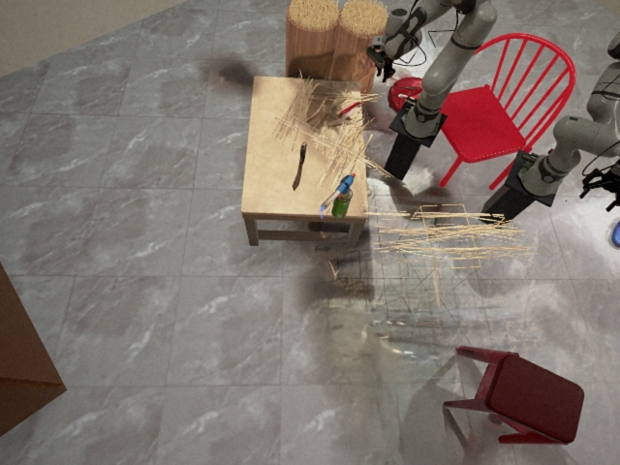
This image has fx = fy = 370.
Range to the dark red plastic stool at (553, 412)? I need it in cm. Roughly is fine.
approx. 133 cm
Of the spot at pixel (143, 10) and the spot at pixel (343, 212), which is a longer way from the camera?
the spot at pixel (143, 10)
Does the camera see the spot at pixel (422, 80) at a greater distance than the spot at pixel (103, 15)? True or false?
false
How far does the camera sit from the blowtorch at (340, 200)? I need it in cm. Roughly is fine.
approx. 148 cm
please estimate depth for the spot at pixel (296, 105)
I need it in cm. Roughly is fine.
approx. 188 cm
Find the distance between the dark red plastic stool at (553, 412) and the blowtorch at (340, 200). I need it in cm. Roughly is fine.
approx. 108 cm
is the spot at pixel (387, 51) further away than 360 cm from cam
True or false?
false
